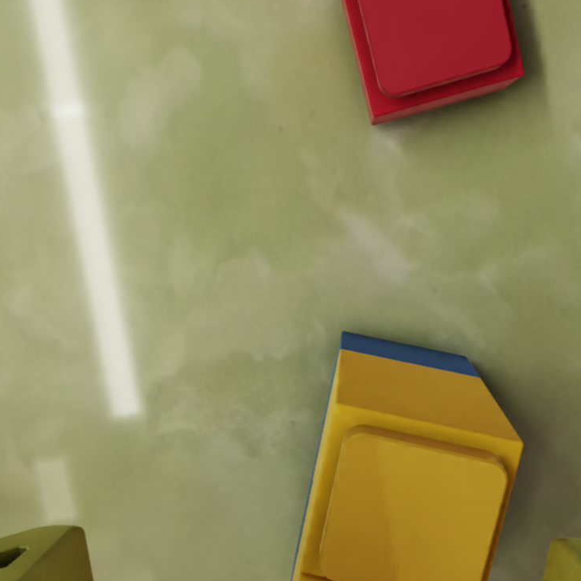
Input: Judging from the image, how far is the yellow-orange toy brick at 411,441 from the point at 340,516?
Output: 1.7 cm.
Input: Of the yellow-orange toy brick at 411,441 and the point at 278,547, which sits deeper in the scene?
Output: The point at 278,547.
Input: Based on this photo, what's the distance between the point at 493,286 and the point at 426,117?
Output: 4.4 cm.
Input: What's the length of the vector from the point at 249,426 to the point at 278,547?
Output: 3.4 cm.
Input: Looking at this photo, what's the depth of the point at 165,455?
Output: 17.8 cm.
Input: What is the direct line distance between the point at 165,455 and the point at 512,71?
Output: 12.6 cm.
